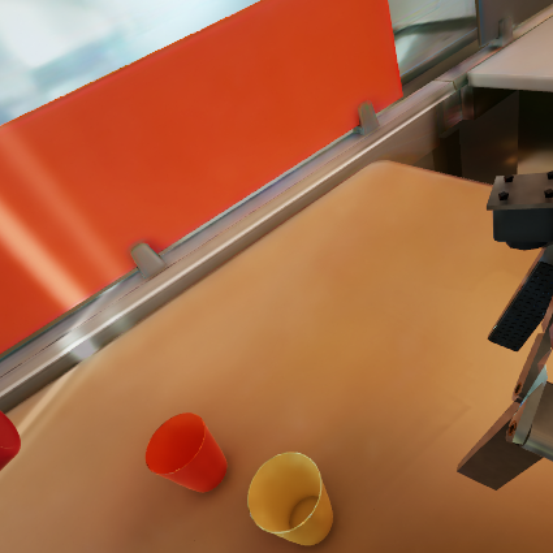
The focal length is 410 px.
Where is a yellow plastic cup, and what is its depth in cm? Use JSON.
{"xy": [292, 496], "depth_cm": 46.5}
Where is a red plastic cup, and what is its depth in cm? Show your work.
Pixel: (201, 462)
Edges: (153, 434), (227, 467)
Size in pixels = √((227 - 153)² + (467 - 434)²) = 81 px
Actual size ≈ 10.0 cm
Depth = focal length × actual size / size in pixels = 410 × 10.0 / 81 = 50.6 cm
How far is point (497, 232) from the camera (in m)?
0.169
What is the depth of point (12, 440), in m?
0.318
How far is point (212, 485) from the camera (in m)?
0.511
